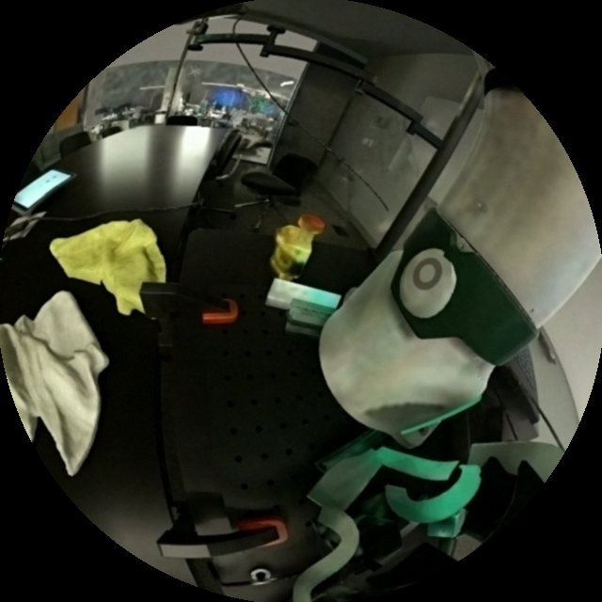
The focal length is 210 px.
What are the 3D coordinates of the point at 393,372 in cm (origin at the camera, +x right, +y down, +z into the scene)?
(5.9, 4.6, 12.0)

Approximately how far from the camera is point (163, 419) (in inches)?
26.44

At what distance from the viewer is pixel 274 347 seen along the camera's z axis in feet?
0.739

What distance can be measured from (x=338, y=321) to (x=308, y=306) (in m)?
0.068

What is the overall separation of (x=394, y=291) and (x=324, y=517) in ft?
0.536

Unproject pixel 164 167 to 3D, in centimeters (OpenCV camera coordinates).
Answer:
(-56.6, -55.1, 61.4)

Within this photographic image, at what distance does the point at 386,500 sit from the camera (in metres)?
0.130

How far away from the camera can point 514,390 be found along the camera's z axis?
0.694 feet

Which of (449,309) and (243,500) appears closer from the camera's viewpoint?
(449,309)

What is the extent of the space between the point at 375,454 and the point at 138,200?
73.2 centimetres

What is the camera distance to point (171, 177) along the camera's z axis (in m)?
0.570

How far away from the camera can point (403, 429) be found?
13.4 centimetres

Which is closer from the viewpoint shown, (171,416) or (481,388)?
(481,388)

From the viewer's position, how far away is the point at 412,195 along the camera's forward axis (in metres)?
0.357

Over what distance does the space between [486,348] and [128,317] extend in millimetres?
389

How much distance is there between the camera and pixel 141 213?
1.285ft

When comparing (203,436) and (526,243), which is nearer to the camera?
(526,243)
